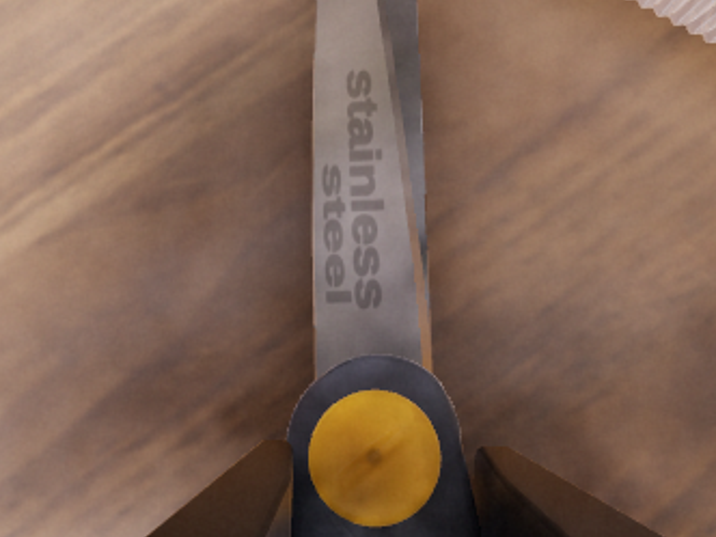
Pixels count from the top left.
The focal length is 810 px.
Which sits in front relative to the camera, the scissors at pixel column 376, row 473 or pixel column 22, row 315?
The scissors at pixel column 376, row 473.

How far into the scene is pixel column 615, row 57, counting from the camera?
Roughly 159 mm.

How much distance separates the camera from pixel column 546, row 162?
Roughly 156 mm.

